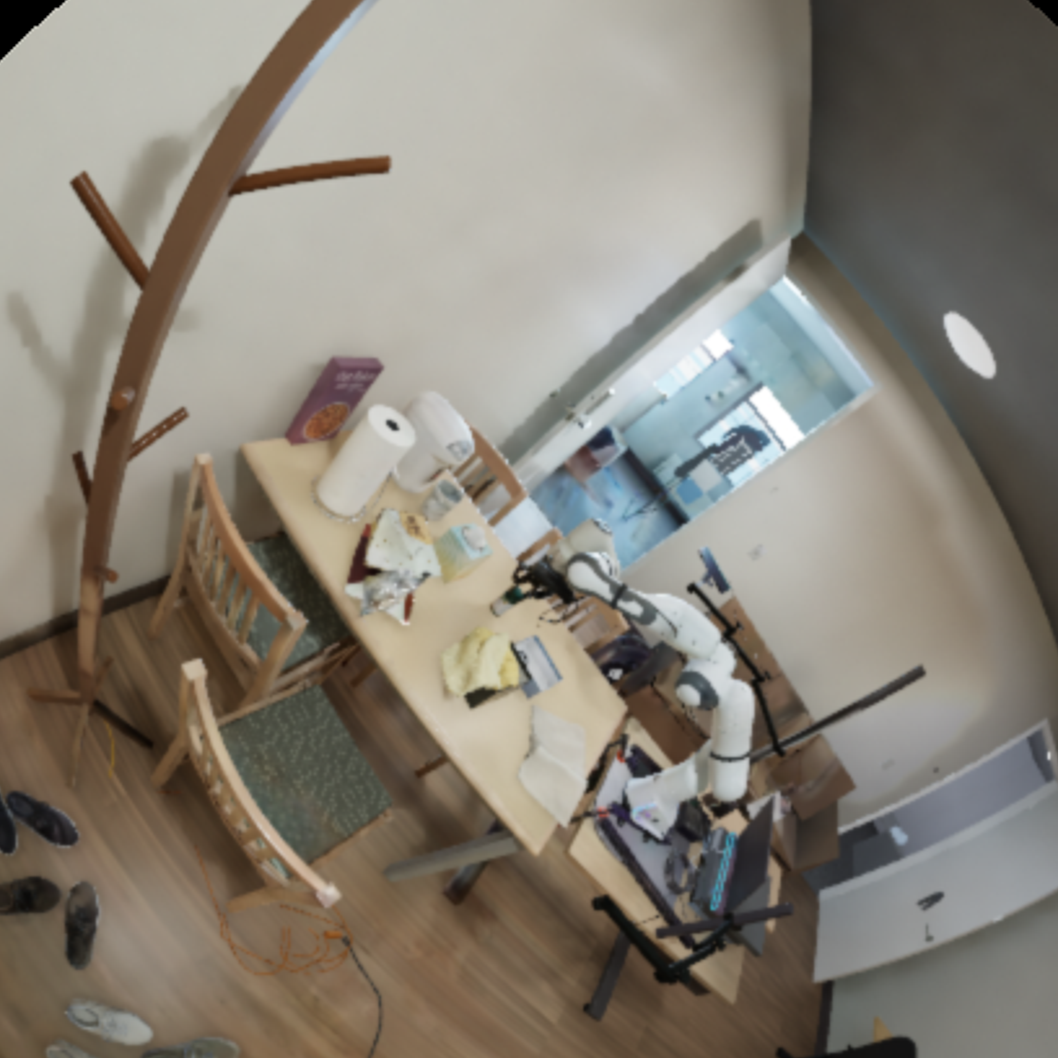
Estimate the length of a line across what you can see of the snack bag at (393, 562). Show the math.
Actual size ≈ 19.0 cm
Opposite edges: (365, 561), (440, 566)
Size in the image = √((440 − 365)² + (566 − 561)²) = 75 px
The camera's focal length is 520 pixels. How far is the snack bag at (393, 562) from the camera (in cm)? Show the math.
Depth = focal length × actual size / size in the image = 520 × 19.0 / 75 = 131.7 cm
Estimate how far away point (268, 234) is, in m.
0.717
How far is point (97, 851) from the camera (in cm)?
93.8
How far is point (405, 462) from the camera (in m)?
1.525
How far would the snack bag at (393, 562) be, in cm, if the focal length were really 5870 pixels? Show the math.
Depth = focal length × actual size / size in the image = 5870 × 19.0 / 75 = 1487.1 cm
